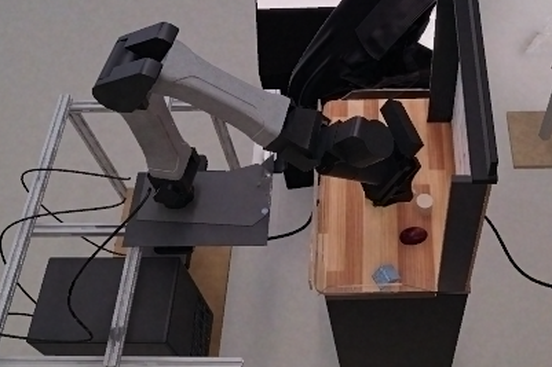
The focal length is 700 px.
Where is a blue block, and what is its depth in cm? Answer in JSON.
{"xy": [381, 272], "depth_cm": 115.5}
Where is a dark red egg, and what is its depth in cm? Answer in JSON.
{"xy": [417, 232], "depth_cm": 119.3}
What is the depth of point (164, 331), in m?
1.208
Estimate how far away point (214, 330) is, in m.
1.512
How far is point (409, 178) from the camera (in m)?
1.087
